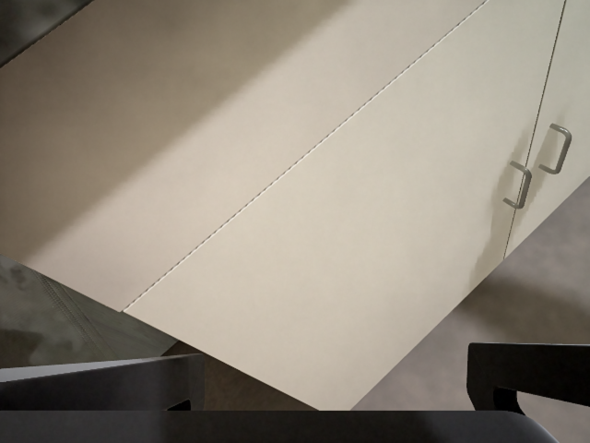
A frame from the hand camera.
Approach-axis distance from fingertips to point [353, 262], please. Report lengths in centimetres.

37 cm

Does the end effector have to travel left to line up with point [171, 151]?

Yes

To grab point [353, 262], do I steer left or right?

Right

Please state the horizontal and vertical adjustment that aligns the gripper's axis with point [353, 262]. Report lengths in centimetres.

6 cm right / 4 cm down

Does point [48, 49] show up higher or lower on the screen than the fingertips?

Higher

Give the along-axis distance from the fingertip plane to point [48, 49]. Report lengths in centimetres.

8 cm

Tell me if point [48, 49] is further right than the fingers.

No

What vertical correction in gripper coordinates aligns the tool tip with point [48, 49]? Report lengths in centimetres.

11 cm up

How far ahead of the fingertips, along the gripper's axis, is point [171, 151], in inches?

6 in

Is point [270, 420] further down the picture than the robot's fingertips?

Yes

